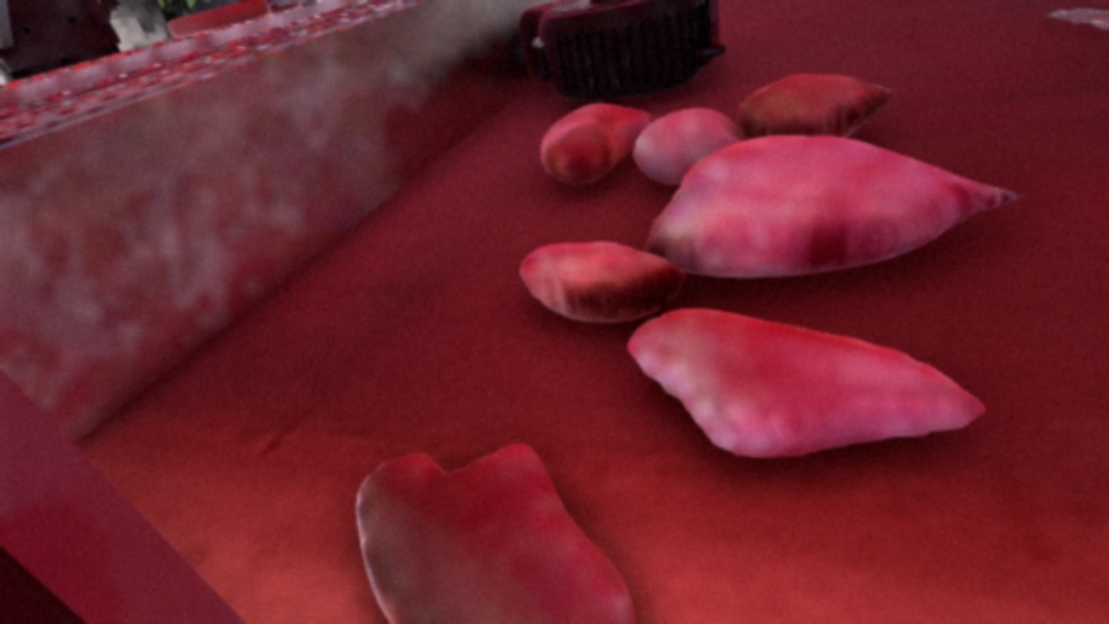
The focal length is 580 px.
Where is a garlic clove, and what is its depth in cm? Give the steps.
Pixel: (706, 351)
Endpoints: (790, 455), (816, 331)
Span in pixels = sqrt((816 - 790)^2 + (455 - 331)^2) = 127 px
Physical span ≈ 1.4 cm
Distance = focal length * physical span / span in pixels = 580 * 1.4 / 127 = 6.4 cm
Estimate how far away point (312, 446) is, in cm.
8.6
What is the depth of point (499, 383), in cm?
8.8
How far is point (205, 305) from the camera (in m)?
0.12
